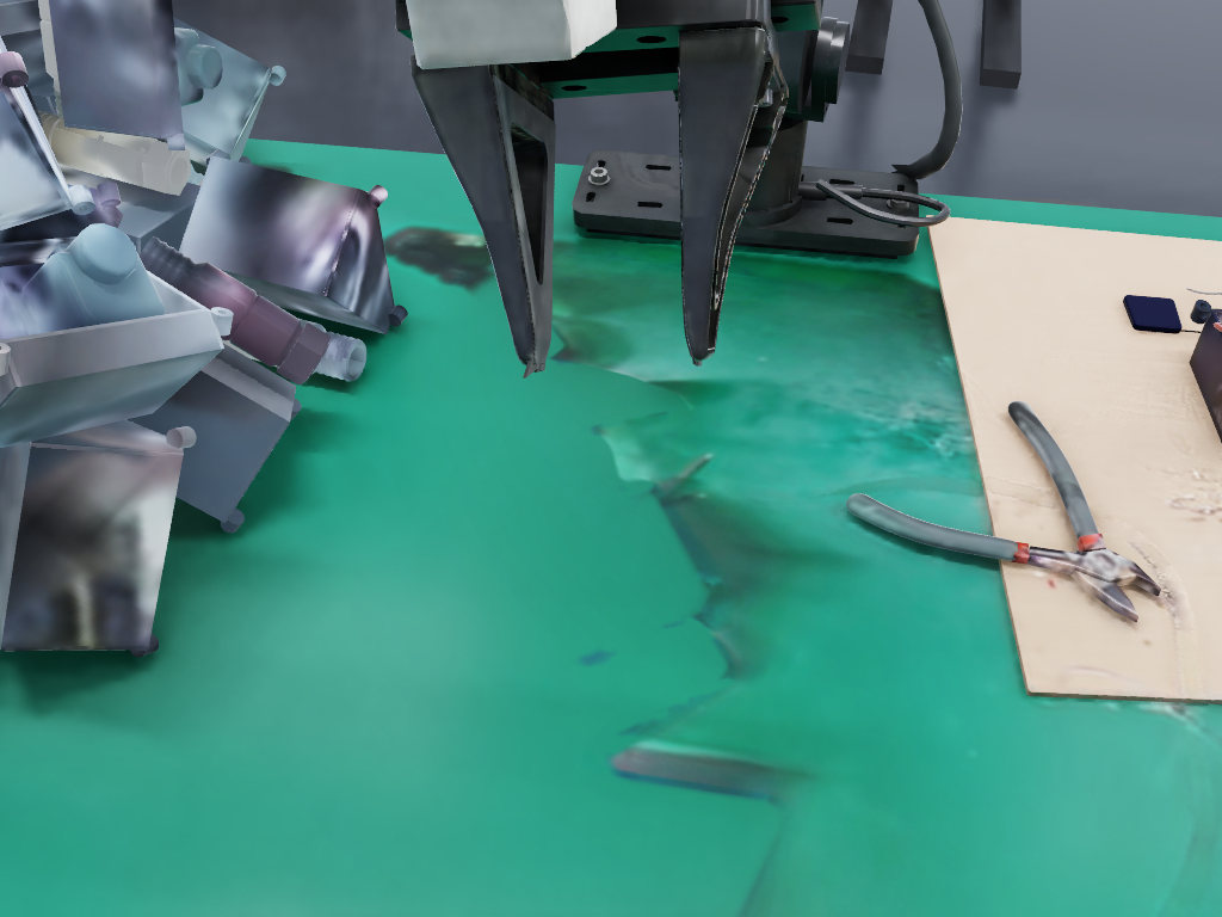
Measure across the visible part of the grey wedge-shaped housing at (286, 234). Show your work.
Actual size ~ 9.8 cm
Opposite edges: (192, 210), (386, 260)
Apparent size = sqrt((386 - 192)**2 + (260 - 210)**2) = 200 px
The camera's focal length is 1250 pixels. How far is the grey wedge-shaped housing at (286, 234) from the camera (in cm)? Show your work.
Distance from the camera = focal length * actual size / apparent size = 1250 * 9.8 / 200 = 61.2 cm
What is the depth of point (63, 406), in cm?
44.3
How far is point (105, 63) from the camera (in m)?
0.609
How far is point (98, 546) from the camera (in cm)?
48.6
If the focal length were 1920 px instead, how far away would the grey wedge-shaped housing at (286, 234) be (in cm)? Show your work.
Distance from the camera = focal length * actual size / apparent size = 1920 * 9.8 / 200 = 94.1 cm
